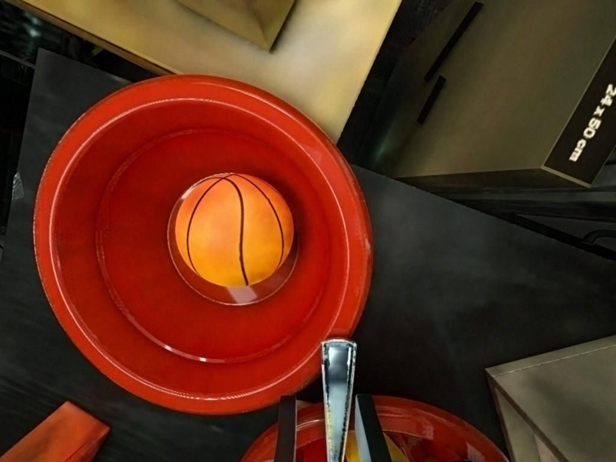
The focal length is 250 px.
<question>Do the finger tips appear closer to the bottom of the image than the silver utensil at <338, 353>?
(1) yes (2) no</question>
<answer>1</answer>
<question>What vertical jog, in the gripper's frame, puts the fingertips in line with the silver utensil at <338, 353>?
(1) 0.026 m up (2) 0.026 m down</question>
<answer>1</answer>
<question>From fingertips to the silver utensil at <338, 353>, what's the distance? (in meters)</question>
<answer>0.028 m.</answer>
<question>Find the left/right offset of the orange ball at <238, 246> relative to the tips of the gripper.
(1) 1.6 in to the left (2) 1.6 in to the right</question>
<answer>1</answer>
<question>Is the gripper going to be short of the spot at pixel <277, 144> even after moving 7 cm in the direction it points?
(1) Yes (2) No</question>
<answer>2</answer>
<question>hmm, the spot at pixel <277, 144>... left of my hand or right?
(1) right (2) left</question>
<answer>2</answer>
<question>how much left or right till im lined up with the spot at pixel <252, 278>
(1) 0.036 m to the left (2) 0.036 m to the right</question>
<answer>1</answer>
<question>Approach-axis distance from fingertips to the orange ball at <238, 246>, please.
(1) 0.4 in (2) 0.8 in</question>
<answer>1</answer>
